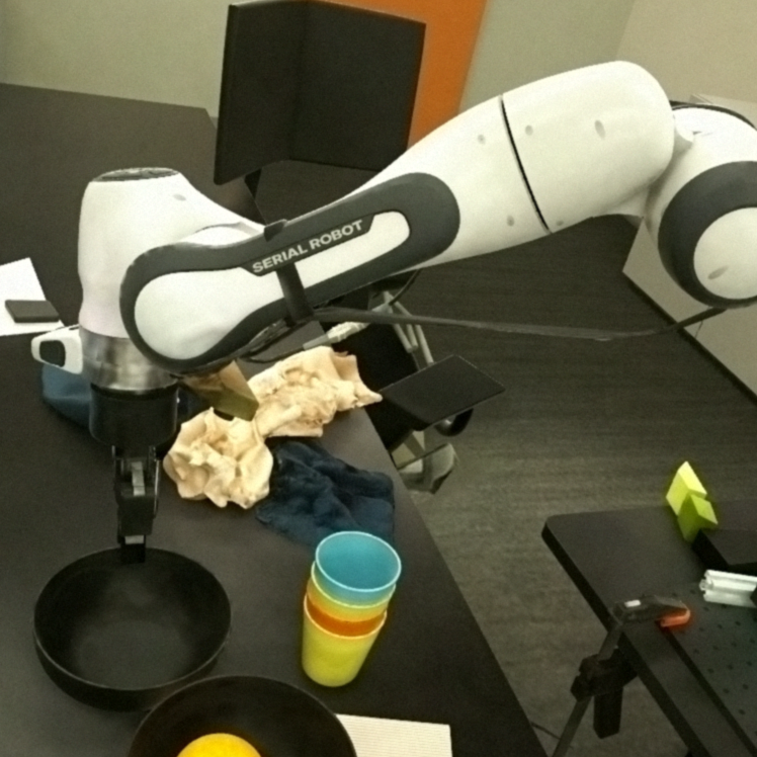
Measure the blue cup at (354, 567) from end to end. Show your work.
Physical size: about 7.6 cm
Endpoints: (314, 558), (397, 578)
Apparent size = sqrt((397 - 314)^2 + (578 - 558)^2) = 85 px
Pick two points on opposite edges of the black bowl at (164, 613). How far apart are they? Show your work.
Physical size: about 17.2 cm
Endpoints: (46, 673), (214, 574)
Apparent size = sqrt((214 - 46)^2 + (673 - 574)^2) = 195 px
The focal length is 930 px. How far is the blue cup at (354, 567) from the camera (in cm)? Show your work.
Depth = focal length * physical size / apparent size = 930 * 7.6 / 85 = 83.2 cm
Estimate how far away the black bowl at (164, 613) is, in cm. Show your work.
Depth = focal length * physical size / apparent size = 930 * 17.2 / 195 = 82.0 cm
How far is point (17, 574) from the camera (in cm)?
90.6
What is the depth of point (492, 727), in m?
0.892
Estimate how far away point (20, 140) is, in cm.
177.4
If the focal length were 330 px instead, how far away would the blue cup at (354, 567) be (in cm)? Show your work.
Depth = focal length * physical size / apparent size = 330 * 7.6 / 85 = 29.5 cm
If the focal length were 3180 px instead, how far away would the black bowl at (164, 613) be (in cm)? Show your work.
Depth = focal length * physical size / apparent size = 3180 * 17.2 / 195 = 280.5 cm
